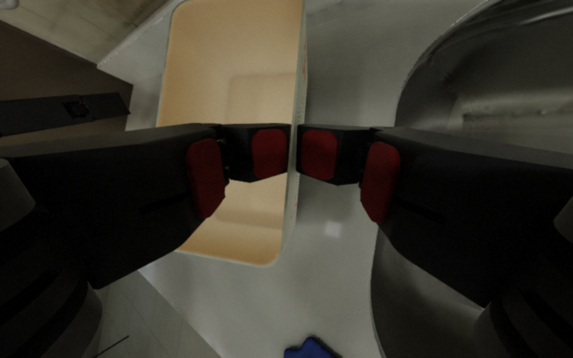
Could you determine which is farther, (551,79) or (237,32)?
(551,79)

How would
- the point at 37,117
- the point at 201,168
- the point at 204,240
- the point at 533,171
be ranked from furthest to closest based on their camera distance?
the point at 37,117, the point at 204,240, the point at 201,168, the point at 533,171

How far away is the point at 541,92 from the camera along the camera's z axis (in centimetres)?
22.3

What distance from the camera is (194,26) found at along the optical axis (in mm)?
170

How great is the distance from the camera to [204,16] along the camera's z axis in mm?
162

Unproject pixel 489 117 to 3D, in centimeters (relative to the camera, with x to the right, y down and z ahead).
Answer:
(32.2, -9.8, 26.4)

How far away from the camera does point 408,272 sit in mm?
298

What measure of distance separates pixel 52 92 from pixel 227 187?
0.705 meters

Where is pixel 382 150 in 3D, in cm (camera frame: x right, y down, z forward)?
(4.0, -1.2, 7.0)

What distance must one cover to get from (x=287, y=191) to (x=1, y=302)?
4.16 inches

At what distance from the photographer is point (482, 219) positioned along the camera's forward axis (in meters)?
0.043

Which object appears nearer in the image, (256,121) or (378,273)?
(256,121)

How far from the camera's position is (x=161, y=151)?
5.3 centimetres

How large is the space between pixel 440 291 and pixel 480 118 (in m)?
0.292

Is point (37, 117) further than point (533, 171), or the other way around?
point (37, 117)

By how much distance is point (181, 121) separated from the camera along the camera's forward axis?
0.557 feet

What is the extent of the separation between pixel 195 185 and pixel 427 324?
39.1 centimetres

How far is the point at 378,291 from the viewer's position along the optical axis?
0.920 feet

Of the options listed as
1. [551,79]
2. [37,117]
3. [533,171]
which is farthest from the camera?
[37,117]

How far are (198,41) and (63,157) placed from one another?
0.208 meters

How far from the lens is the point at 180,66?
0.539ft

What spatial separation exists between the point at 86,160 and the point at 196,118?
0.554 ft

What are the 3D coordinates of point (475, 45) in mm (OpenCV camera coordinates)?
(211, -150, 185)
